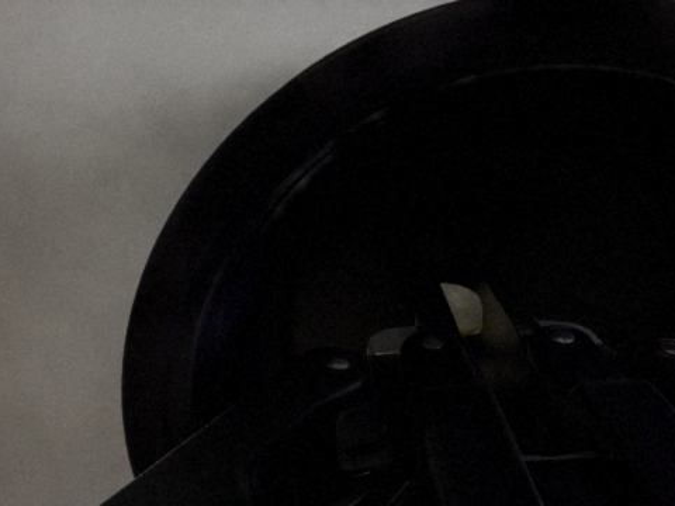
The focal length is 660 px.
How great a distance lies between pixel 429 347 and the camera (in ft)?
0.405

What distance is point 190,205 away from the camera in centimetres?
12.7

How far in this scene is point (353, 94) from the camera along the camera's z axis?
0.396ft

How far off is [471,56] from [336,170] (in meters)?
0.061

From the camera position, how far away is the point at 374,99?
0.124 metres

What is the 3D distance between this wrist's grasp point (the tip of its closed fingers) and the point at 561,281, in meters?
0.038

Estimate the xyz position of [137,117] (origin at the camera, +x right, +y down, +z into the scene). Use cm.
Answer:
(-6.7, -4.5, 21.9)

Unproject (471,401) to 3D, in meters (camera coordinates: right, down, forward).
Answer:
(0.020, 0.022, 0.098)

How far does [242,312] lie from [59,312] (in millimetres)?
102

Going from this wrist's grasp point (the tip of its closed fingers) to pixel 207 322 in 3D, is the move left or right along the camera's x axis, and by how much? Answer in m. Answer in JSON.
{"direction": "left", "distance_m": 0.058}

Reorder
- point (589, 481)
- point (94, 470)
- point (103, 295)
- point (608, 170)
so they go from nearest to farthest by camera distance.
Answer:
1. point (589, 481)
2. point (608, 170)
3. point (103, 295)
4. point (94, 470)

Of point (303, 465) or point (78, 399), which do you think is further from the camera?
point (78, 399)

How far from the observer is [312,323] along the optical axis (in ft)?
0.617

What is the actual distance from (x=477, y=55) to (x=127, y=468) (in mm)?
219

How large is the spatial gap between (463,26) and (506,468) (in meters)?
0.076

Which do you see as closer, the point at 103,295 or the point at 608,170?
the point at 608,170

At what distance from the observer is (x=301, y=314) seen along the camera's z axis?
0.187 meters

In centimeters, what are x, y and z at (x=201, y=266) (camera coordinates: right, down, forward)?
(-2.8, 0.3, 13.3)

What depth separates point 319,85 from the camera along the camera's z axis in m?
0.120

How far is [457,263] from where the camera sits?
0.183 m

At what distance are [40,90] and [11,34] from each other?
1.9 centimetres

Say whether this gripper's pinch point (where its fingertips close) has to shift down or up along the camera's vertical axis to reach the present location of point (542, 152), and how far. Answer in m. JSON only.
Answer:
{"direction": "up", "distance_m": 0.041}

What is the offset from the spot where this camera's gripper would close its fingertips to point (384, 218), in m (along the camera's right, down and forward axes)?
(-0.017, -0.024, 0.007)

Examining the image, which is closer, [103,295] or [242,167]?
[242,167]

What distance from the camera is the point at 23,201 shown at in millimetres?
227

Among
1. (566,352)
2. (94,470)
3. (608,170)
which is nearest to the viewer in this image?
(566,352)

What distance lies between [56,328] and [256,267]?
0.111 m
